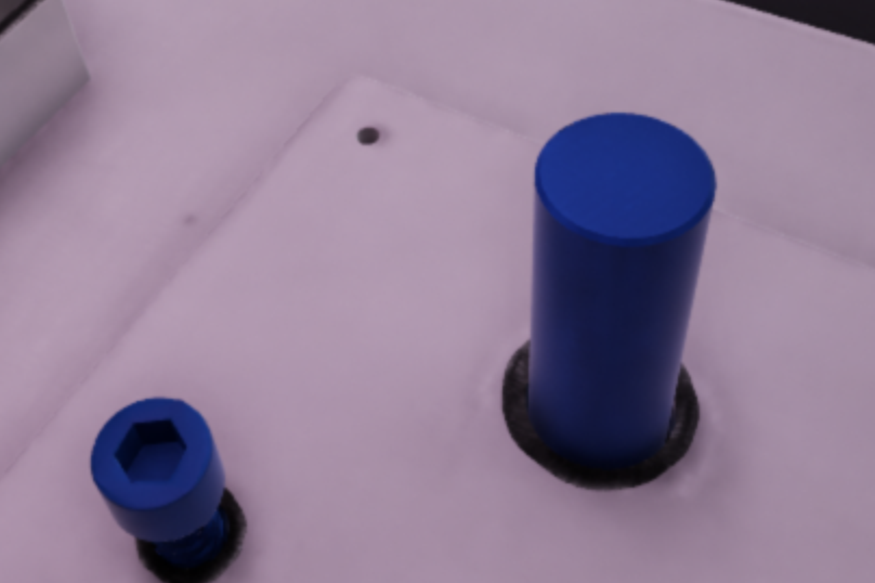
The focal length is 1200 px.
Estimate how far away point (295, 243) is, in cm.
16.1
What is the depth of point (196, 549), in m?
0.132
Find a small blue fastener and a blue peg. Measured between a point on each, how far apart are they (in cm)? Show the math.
Small blue fastener: at (154, 460), depth ≈ 12.6 cm
Blue peg: at (585, 363), depth ≈ 12.0 cm
Gap in the image plane ≈ 4.5 cm
Depth gap = 12.6 - 12.0 = 0.6 cm
Straight-line distance = sqrt(gap in the image plane^2 + depth gap^2) = sqrt(4.5^2 + 0.6^2) = 4.5 cm
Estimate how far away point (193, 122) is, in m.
0.192
